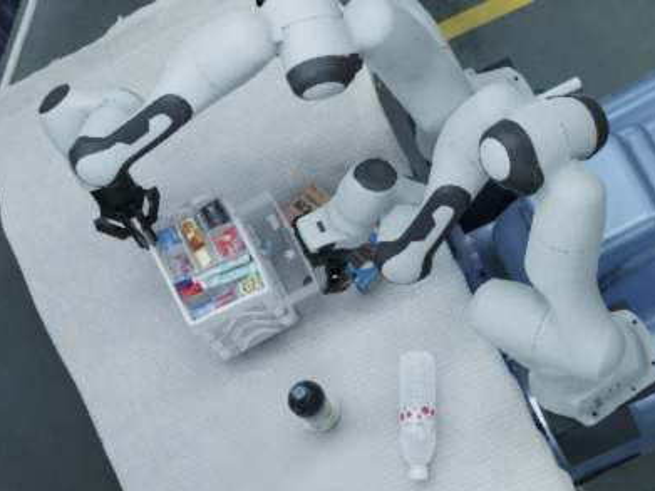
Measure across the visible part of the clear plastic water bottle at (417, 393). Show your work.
Physical size: about 19.8 cm
Edge pixels: (417, 352), (417, 465)
Size in pixels = 465 - 352 = 113 px
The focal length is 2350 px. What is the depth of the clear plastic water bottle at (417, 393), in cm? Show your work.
Distance from the camera = focal length * physical size / size in pixels = 2350 * 19.8 / 113 = 411.8 cm
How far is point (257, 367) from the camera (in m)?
4.23
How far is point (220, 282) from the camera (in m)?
4.06
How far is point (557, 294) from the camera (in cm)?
364.1
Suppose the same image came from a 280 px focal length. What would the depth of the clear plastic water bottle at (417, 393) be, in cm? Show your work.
Distance from the camera = focal length * physical size / size in pixels = 280 * 19.8 / 113 = 49.1 cm
